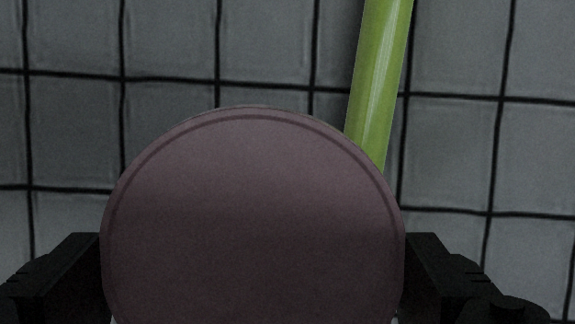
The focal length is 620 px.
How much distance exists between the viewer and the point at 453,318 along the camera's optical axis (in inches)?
3.92

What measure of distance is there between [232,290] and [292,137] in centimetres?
3.5

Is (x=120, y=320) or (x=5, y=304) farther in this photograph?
(x=120, y=320)

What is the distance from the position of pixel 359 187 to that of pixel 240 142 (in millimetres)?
26

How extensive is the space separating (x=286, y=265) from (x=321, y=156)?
2.5cm

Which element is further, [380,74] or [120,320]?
[380,74]

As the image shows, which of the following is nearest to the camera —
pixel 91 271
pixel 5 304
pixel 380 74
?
pixel 5 304

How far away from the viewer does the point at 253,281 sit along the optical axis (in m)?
0.132

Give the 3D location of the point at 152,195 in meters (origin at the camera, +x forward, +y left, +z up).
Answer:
(0.128, 0.028, -0.007)

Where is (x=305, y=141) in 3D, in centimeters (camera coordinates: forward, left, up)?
(12.6, -0.4, 0.4)

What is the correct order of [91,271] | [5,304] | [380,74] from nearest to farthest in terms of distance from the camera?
[5,304] → [91,271] → [380,74]

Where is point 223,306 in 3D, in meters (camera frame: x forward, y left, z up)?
(0.133, 0.014, -0.031)

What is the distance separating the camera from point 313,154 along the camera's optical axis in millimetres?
126

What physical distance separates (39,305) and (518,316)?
0.074m

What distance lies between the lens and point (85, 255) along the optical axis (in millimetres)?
120

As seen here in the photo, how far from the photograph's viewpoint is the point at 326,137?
0.125 meters

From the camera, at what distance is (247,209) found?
0.128 metres

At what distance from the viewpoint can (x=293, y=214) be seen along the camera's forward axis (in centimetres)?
12.9

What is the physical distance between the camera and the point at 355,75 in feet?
0.759

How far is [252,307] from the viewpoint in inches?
5.23

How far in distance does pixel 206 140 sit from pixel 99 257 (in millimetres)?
33
